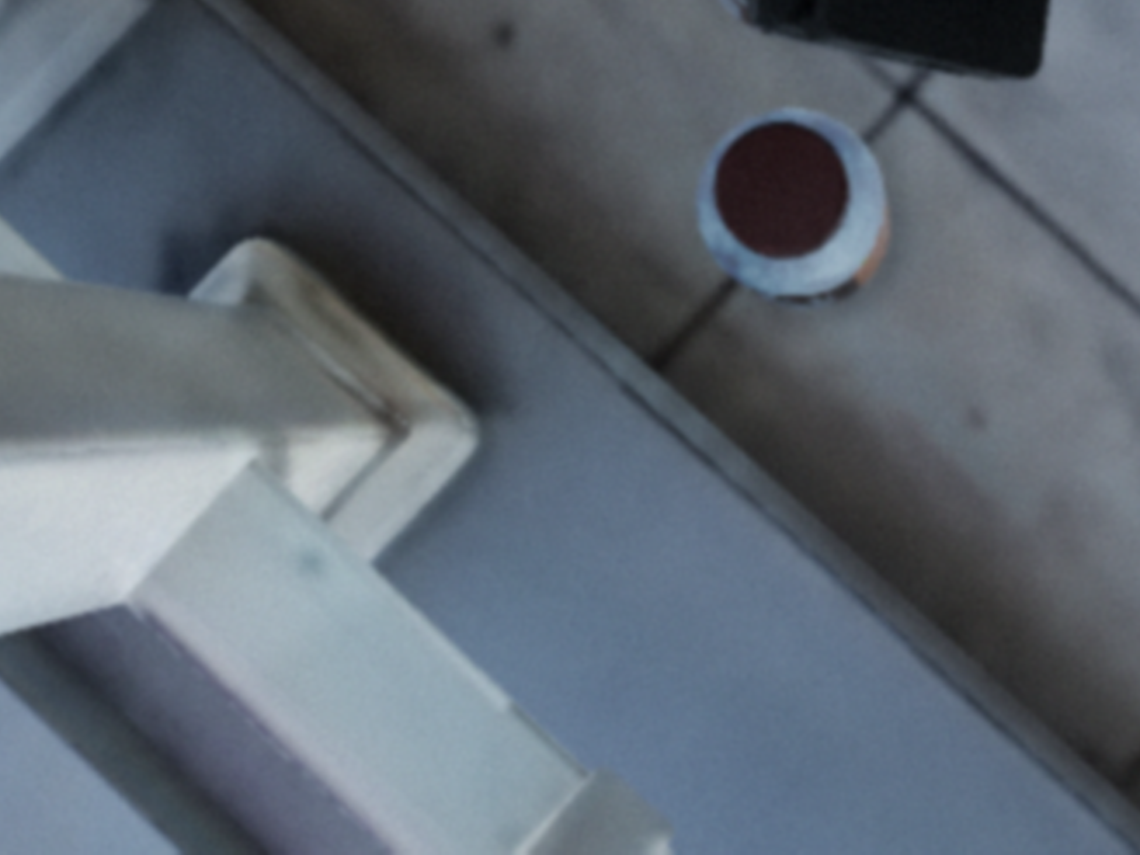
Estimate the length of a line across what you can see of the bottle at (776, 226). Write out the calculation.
Actual span ~ 5.3 cm
Edges: (730, 273), (861, 143)
Span in pixels = sqrt((861 - 730)**2 + (273 - 143)**2) = 185 px
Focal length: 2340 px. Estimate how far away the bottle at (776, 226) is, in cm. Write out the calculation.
Distance from the camera = focal length * actual span / span in pixels = 2340 * 5.3 / 185 = 67.0 cm
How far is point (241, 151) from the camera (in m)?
0.62
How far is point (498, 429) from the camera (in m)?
0.61
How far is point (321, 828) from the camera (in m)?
0.60
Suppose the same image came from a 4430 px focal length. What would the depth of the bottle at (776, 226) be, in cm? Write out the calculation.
Distance from the camera = focal length * actual span / span in pixels = 4430 * 5.3 / 185 = 126.9 cm
